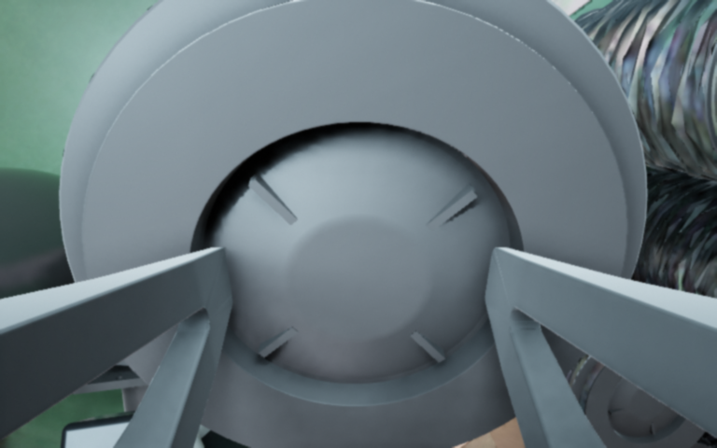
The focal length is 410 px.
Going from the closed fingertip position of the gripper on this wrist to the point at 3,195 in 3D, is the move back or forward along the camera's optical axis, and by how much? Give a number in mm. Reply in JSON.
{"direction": "forward", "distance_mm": 128}

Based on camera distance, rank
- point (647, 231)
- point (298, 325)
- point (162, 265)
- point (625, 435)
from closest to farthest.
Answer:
point (162, 265)
point (298, 325)
point (625, 435)
point (647, 231)

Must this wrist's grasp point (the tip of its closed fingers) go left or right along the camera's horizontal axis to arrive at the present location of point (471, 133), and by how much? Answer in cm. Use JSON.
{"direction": "right", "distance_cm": 2.0}

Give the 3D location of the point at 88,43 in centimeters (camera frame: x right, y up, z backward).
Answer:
(-21.0, 14.1, -31.8)

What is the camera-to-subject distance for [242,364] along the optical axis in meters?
0.097

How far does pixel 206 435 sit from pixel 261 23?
0.348m

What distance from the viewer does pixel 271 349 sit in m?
0.097

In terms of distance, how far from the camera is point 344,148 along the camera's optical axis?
8.0 centimetres

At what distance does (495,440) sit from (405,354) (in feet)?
2.344

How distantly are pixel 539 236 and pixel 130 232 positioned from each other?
81 mm

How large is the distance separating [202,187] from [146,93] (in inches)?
0.71

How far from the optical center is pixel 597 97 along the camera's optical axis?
0.077 meters

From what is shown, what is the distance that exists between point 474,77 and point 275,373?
82mm

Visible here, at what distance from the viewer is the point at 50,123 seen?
32.9cm

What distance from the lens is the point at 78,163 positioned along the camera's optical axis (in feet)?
0.263

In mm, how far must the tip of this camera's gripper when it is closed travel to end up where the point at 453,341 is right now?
31

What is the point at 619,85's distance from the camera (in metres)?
0.076

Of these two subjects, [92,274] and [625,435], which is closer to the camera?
[92,274]

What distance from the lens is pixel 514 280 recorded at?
77 mm

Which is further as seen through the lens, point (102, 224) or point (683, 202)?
point (683, 202)

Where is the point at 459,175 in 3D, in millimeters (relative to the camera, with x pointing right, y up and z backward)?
(21, 10, -83)

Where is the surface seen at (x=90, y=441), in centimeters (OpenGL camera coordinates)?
(-13.3, -10.7, -20.2)

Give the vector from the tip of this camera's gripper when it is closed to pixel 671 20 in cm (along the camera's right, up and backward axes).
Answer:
(17.5, 12.5, -13.6)

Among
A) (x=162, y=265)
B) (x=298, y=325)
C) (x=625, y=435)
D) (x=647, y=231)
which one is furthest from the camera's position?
(x=647, y=231)

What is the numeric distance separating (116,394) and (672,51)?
0.509 meters

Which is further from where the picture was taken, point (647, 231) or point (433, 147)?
point (647, 231)

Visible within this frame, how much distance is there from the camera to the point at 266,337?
0.099 metres
